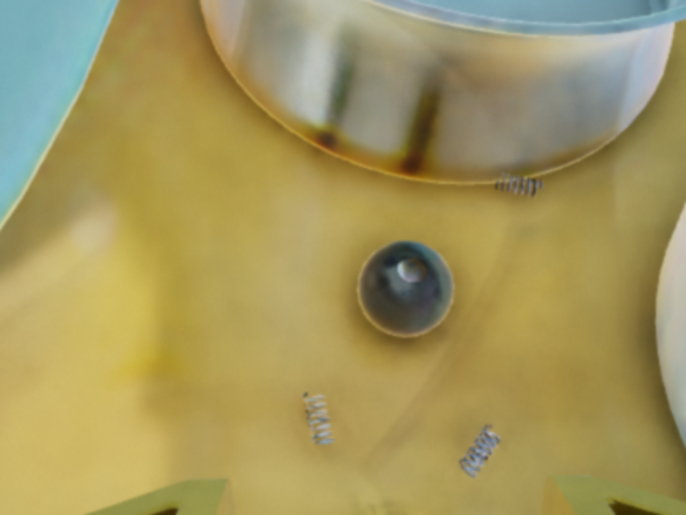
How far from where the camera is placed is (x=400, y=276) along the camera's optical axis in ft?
0.539

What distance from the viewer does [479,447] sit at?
17.0cm

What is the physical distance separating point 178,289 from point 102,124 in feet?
0.141

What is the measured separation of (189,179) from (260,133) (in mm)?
19

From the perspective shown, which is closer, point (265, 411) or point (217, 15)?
point (265, 411)

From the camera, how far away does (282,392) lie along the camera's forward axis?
0.171 metres

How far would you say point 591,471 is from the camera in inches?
6.68

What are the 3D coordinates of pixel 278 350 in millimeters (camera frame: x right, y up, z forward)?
(-12, -18, 174)

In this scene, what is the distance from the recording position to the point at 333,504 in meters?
0.162

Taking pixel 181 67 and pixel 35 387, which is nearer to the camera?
pixel 35 387

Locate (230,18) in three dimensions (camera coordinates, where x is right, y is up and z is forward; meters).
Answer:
(-0.024, 0.052, 0.196)

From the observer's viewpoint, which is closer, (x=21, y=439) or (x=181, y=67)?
(x=21, y=439)

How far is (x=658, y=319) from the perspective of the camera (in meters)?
0.182

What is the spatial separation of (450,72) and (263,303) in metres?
0.057

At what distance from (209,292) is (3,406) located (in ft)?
0.141

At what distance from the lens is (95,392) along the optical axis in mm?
167

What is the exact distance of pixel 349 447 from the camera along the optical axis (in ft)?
0.547
